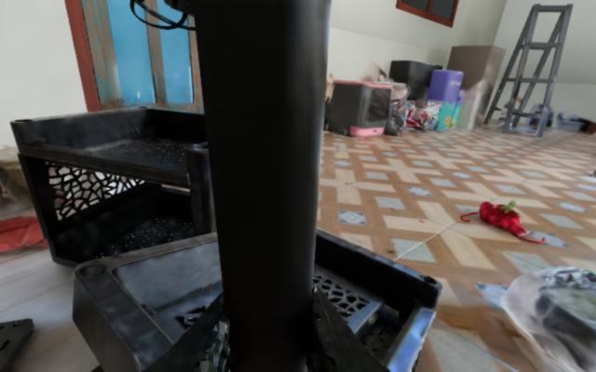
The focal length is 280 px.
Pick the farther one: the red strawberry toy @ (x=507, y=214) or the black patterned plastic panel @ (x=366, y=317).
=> the red strawberry toy
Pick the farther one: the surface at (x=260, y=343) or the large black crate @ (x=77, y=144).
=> the large black crate @ (x=77, y=144)
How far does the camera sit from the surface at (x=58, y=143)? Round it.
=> 50 centimeters
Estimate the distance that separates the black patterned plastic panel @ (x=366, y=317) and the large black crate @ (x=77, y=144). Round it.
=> 60 centimeters
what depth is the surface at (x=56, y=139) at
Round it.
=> 50 centimeters
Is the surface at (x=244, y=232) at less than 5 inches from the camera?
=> yes
